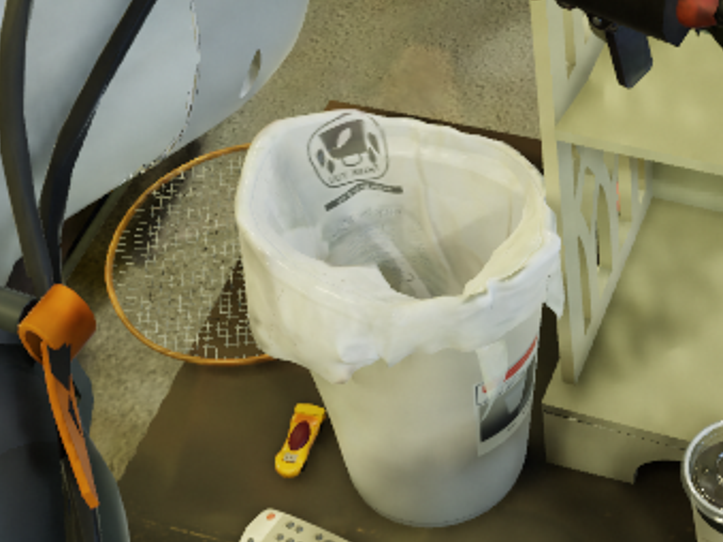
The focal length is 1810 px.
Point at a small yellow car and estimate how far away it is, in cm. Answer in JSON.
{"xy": [293, 449], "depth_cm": 160.4}
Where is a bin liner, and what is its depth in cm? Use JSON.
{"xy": [459, 199], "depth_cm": 147.2}
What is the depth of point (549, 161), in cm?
135.0
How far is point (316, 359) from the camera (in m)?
1.337
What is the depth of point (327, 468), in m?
1.605
